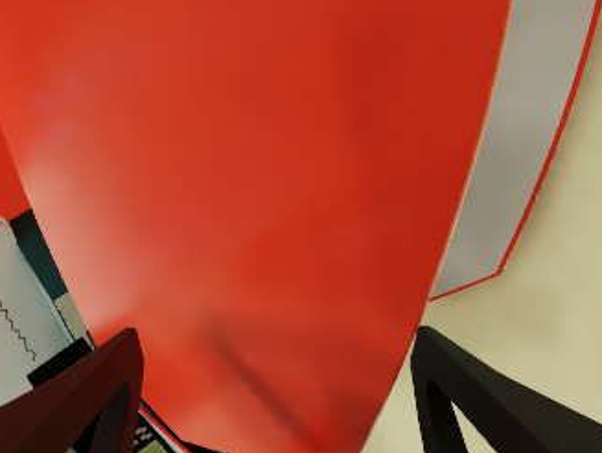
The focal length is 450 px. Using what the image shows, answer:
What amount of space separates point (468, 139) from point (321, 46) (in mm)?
21

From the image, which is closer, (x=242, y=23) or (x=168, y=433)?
(x=242, y=23)

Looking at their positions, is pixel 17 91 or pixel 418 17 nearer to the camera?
pixel 418 17

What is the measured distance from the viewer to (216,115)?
7.2 centimetres

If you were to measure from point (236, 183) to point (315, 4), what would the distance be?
0.037 meters

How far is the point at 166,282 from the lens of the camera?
12.9 cm

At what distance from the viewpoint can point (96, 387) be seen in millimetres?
82

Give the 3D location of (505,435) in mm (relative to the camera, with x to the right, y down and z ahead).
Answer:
(37, 36, 68)

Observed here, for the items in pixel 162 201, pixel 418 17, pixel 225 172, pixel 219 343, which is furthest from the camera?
pixel 219 343

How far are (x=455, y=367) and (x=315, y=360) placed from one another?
31mm

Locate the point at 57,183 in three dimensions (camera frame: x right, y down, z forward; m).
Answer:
(-0.101, -0.019, 0.168)

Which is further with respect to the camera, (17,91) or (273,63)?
(17,91)

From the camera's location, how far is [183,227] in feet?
0.334

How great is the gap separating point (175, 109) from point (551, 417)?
0.087m

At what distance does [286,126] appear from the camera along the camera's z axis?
0.205 ft

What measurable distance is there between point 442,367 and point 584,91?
0.104 metres

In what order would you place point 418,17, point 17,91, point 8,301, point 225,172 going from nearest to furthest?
point 418,17 → point 225,172 → point 17,91 → point 8,301

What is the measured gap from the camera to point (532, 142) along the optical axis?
0.143m

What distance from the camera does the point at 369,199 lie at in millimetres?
59

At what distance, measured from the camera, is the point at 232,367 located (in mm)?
127

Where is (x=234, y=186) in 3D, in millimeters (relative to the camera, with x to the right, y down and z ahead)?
(-12, -7, 79)

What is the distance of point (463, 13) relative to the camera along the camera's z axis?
3.8cm
